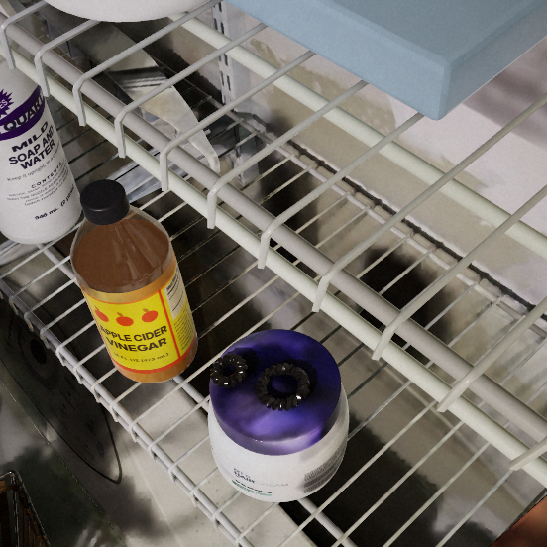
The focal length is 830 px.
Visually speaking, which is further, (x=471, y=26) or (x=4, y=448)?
(x=4, y=448)

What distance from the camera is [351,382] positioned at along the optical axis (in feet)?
3.677

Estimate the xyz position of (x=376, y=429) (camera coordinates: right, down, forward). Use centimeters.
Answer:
(14.2, 21.6, 115.2)

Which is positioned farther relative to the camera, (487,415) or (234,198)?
(234,198)

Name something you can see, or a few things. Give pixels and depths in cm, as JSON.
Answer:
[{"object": "larger coiled hair tie", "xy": [289, 369], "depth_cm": 55.4}, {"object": "small coiled hair tie", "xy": [226, 382], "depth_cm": 54.9}, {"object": "white jar", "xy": [248, 473], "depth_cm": 56.3}, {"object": "black-capped bottle", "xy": [142, 251], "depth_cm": 55.5}]

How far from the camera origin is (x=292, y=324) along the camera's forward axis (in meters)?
1.157

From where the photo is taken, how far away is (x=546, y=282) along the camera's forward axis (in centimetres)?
69.4

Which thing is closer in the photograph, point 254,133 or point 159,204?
point 254,133

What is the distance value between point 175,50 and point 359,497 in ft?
2.615

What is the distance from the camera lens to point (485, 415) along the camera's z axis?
235 mm

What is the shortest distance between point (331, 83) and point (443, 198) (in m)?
0.147

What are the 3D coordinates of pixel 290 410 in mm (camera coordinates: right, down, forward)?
(11, 90, 545)

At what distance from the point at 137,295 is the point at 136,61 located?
39.1 cm

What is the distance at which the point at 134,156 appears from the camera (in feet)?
1.016

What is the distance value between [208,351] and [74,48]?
0.710 meters

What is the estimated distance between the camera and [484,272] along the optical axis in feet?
2.460

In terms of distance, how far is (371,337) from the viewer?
0.832 ft

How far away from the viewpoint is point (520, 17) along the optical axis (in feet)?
0.908
